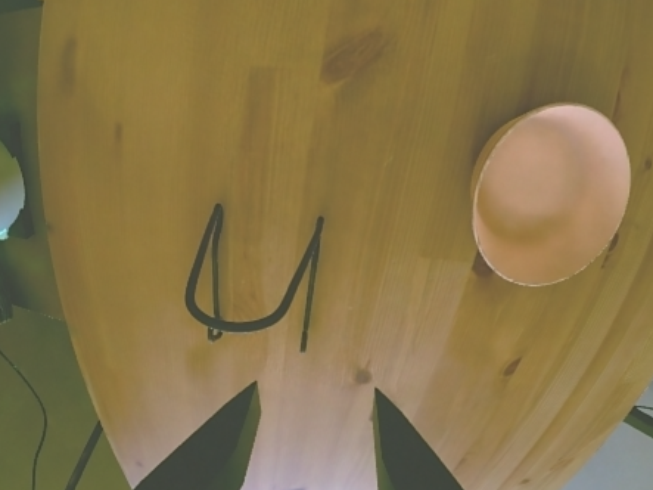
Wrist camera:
hmm, the black wire stand at pixel <204, 318>... left of my hand or right? left
What left/right and up/down correction puts the pink bowl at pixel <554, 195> dead ahead of the jaws? Measure in millimeters. Just the number. Positive means left and down. (-177, -41)
What two moves in the plane normal to the approach direction would put the TCP in line with the point at <540, 78>? Measure in millimeters. Just the number. Use signs: + is left and down. (-152, -129)
